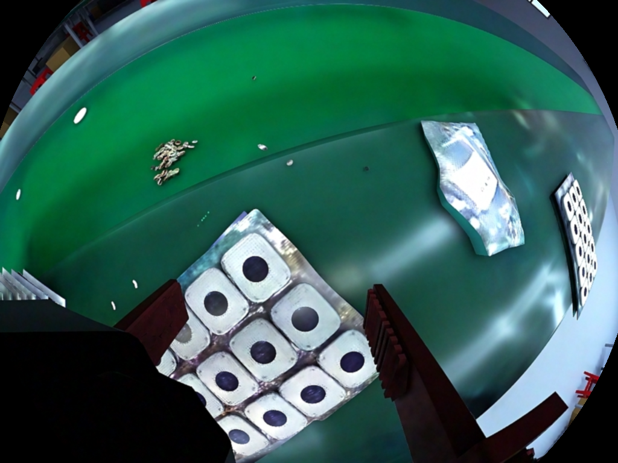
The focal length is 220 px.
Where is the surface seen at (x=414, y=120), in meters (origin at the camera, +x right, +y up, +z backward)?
(0.110, 0.116, -0.197)

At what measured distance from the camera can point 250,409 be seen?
130 mm

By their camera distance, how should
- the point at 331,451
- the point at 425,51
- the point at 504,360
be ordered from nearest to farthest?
the point at 331,451 → the point at 504,360 → the point at 425,51

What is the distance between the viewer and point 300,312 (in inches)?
5.78

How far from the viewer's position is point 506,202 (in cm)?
17.6

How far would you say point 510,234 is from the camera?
16.4cm

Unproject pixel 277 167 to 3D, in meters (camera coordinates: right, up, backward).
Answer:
(-0.026, 0.052, -0.177)

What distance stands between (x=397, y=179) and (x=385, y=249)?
0.207ft

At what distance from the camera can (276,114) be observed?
7.51 inches

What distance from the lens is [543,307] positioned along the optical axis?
0.557ft

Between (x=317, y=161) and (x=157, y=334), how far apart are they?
0.164 m

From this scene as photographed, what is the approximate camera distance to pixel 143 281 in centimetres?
15.4

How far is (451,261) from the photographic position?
17.2cm

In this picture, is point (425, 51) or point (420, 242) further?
point (425, 51)

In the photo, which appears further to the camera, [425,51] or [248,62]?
[425,51]

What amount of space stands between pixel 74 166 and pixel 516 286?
0.568 m

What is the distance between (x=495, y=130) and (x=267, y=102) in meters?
0.298
